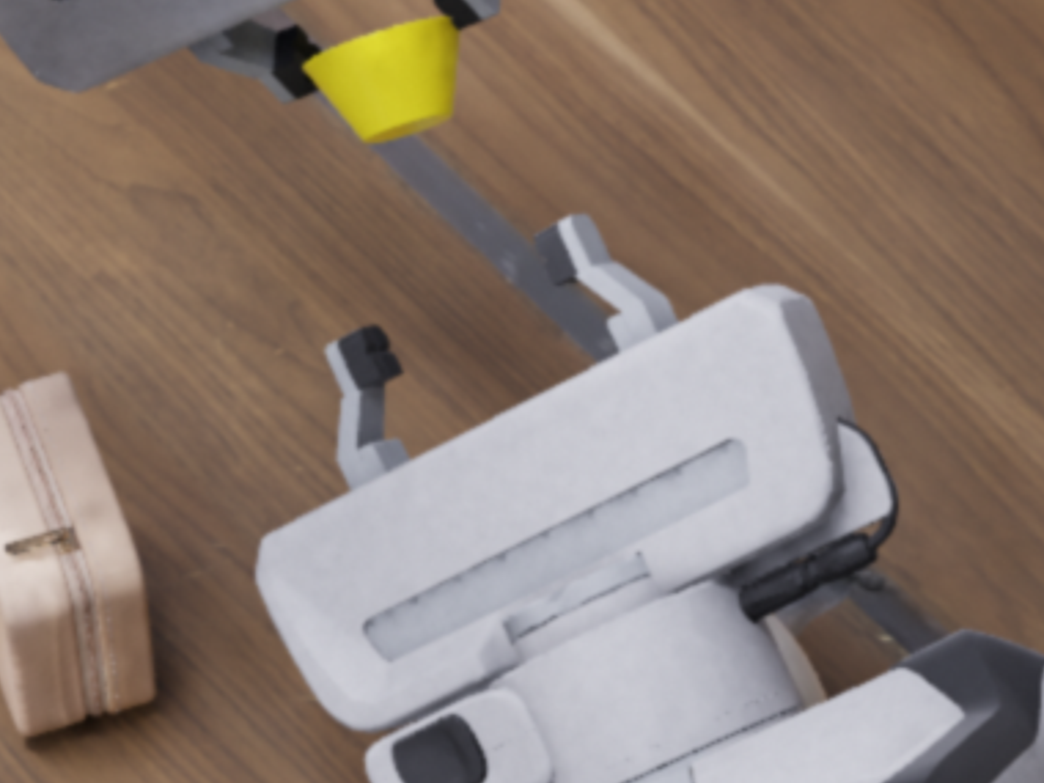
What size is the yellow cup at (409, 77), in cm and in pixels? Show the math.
True size: about 4.3 cm
Opposite edges: (332, 103), (458, 61)
Apparent size = sqrt((458 - 332)^2 + (103 - 61)^2) = 133 px
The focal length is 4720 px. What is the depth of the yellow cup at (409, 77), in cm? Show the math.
Depth = focal length * true size / apparent size = 4720 * 4.3 / 133 = 152.6 cm
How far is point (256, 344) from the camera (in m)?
1.778
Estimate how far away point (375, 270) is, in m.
1.797
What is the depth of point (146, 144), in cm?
183.3
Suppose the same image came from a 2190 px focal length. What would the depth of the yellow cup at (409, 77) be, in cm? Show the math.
Depth = focal length * true size / apparent size = 2190 * 4.3 / 133 = 70.8 cm
